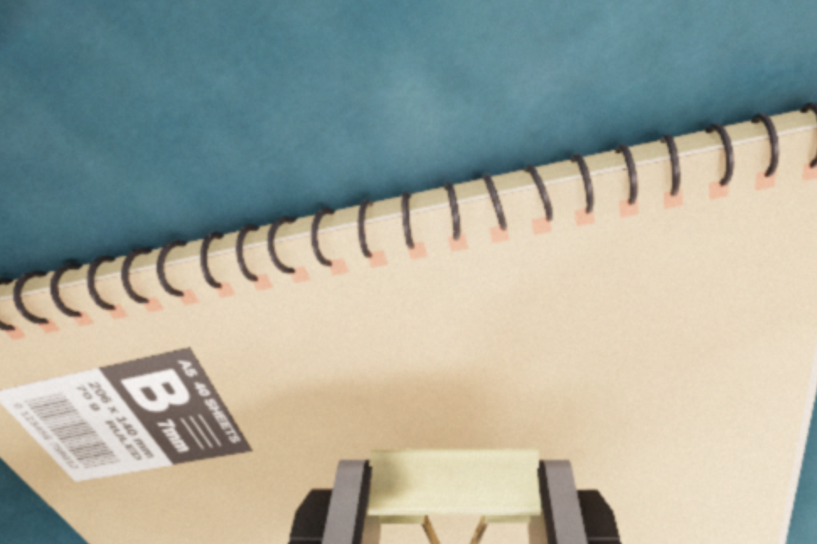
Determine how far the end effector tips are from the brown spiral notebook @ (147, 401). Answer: The gap is 8.3cm.
